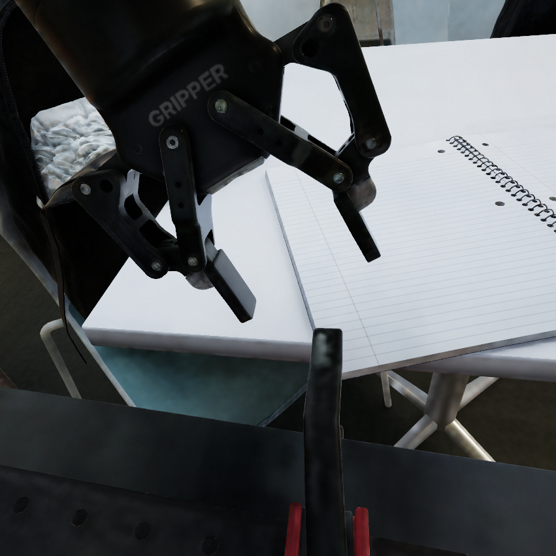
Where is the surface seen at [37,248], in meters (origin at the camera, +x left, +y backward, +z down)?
(0.355, -0.613, -0.043)

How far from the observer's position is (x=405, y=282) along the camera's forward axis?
29.2 cm

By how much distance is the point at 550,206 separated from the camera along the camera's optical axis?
0.349 metres

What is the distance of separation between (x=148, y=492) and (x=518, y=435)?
100.6 centimetres

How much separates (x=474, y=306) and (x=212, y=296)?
0.177 m

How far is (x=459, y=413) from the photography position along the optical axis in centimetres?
99.7

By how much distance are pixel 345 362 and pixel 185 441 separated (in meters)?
0.104

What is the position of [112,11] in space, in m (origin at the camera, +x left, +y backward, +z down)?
(0.055, -0.138, -0.088)

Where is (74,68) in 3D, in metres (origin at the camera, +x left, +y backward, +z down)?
(0.076, -0.156, -0.078)

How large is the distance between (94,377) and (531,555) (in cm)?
120.3

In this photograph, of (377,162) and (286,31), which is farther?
(286,31)

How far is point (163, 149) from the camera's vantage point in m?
0.177

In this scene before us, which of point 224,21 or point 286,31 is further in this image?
point 286,31

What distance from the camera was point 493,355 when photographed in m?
0.248

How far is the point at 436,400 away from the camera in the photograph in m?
0.837

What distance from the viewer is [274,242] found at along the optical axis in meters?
0.354

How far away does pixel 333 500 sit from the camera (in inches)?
5.07

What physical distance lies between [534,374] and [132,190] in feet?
0.820

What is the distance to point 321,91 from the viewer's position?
645 millimetres

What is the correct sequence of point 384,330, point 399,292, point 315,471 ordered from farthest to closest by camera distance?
1. point 399,292
2. point 384,330
3. point 315,471

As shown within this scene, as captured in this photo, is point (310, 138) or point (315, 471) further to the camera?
point (310, 138)

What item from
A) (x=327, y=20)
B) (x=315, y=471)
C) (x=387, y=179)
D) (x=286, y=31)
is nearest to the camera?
(x=315, y=471)
